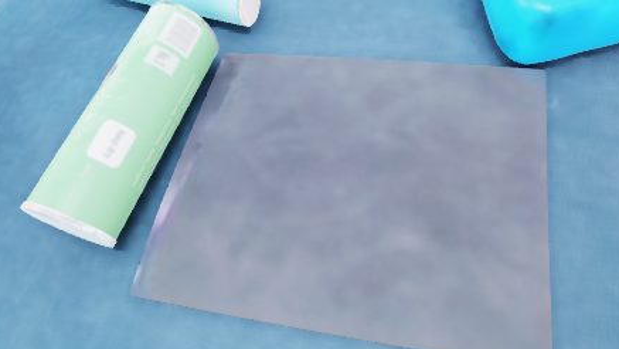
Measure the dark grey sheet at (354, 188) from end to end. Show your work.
True size ≈ 29.7 cm
Edge pixels: (178, 159), (547, 221)
Apparent size = √((547 - 178)² + (221 - 159)²) = 374 px
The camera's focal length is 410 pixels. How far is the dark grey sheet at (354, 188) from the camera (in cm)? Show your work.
Depth = focal length · true size / apparent size = 410 · 29.7 / 374 = 32.6 cm
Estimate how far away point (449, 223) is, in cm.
30.9
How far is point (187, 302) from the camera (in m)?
0.307
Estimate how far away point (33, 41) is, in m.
0.442
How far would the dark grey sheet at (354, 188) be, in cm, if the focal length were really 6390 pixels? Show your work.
Depth = focal length · true size / apparent size = 6390 · 29.7 / 374 = 507.4 cm
